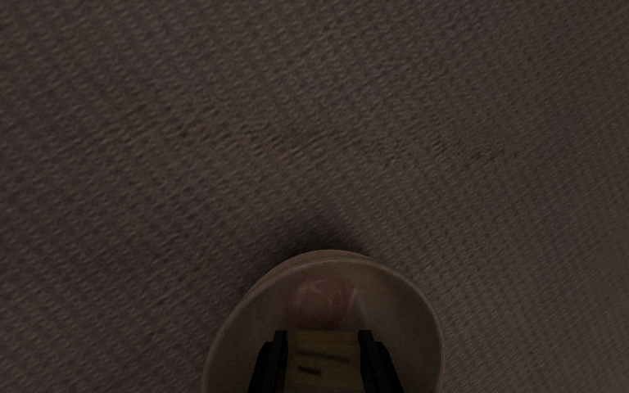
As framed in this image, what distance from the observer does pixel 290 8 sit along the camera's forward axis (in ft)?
0.41

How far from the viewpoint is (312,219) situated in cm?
13.8

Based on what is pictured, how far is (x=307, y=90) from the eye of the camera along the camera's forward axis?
0.13 m

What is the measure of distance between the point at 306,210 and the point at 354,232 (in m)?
0.04

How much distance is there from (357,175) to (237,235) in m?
0.10

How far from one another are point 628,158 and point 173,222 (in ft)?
1.35

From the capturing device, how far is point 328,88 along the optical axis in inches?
5.20

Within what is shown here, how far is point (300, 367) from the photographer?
0.341ft

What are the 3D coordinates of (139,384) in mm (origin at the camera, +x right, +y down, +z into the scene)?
(-123, 132, 128)

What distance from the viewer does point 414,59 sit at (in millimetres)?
140

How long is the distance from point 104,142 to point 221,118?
2.84 inches

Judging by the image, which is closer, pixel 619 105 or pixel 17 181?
pixel 17 181

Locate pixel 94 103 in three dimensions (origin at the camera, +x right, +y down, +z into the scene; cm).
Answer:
(-13.5, -5.7, 11.2)

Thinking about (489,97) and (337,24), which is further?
(489,97)

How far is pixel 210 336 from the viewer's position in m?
0.13

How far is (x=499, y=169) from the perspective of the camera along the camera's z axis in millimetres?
158

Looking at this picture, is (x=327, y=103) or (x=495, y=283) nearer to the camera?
(x=327, y=103)

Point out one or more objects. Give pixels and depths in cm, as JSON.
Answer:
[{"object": "pale yellow block", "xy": [321, 362], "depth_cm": 10.5}]
